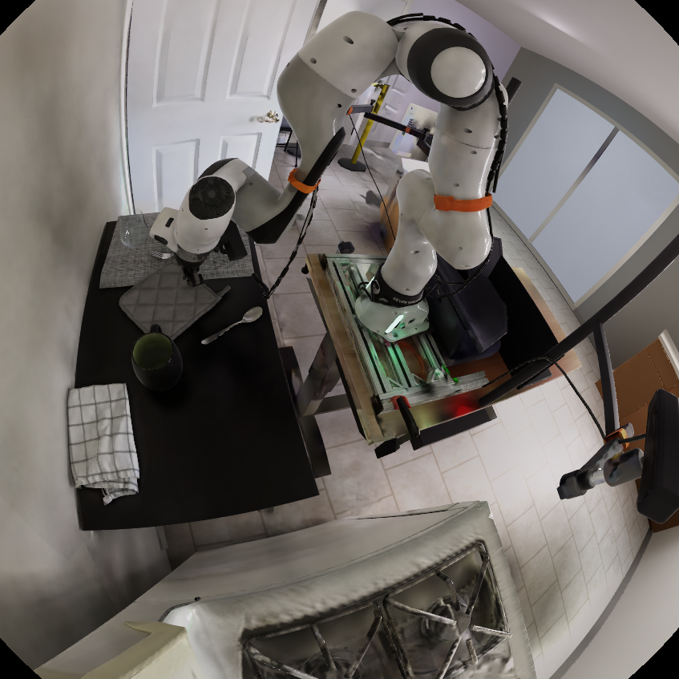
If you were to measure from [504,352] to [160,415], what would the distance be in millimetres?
1037

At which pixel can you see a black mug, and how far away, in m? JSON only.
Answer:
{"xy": [156, 357], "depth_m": 0.600}

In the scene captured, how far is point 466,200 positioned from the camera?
0.455 metres

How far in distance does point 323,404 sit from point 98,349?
974 millimetres

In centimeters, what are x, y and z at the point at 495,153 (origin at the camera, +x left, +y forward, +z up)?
(-25.4, 39.8, 30.1)

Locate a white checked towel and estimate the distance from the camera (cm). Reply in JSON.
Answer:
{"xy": [96, 450], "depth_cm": 44.4}

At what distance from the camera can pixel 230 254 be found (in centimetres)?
57.6

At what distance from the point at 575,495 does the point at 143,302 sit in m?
0.900

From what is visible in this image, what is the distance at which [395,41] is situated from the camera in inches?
10.02

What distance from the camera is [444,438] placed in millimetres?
1358

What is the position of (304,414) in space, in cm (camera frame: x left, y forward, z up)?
(14.8, 127.6, -31.7)

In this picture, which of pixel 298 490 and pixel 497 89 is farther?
pixel 298 490

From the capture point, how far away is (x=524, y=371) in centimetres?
68.4

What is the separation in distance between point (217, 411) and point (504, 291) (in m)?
0.899

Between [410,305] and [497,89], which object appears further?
[410,305]

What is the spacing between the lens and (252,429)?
0.608 m

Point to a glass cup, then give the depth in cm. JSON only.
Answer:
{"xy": [132, 227], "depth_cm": 67.5}

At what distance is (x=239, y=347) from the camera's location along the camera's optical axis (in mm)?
700

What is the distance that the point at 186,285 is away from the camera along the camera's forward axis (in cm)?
73.1
